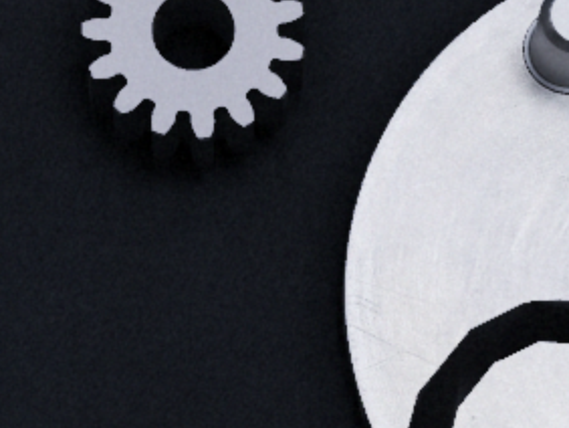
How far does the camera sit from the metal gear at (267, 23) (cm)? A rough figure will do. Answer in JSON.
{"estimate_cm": 91}

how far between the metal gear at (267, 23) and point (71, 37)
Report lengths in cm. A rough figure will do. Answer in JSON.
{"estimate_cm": 5}

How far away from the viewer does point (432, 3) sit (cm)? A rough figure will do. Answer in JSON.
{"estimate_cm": 93}

